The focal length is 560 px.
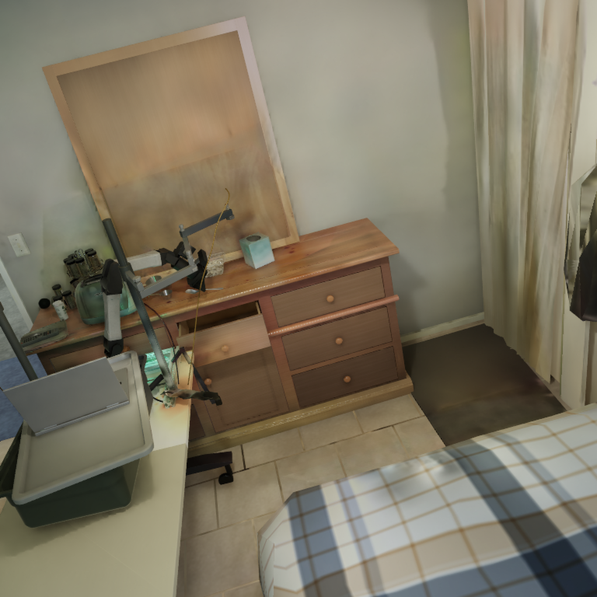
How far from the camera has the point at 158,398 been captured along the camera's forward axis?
2201 millimetres

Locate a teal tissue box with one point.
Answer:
(259,246)

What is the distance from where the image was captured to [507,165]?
265.5 centimetres

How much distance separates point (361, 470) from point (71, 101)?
2144 millimetres

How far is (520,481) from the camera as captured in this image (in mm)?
1518

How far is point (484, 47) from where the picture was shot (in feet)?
8.57

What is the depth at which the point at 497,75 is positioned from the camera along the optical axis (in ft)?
8.38

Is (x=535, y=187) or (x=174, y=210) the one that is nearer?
(x=535, y=187)

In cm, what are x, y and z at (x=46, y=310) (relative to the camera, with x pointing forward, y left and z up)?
(285.8, 128.5, -6.1)

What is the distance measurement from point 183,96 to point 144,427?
1583 millimetres

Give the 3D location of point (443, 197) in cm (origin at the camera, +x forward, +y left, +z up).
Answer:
(309.7, -80.0, 56.0)

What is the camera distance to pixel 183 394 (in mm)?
2100

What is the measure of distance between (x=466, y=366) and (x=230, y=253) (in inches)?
56.93

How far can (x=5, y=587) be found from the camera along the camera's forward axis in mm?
1561

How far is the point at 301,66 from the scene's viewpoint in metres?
2.66

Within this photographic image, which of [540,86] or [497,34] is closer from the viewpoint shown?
[540,86]

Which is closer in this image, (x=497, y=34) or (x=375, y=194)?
(x=497, y=34)

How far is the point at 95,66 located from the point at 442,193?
6.077 ft
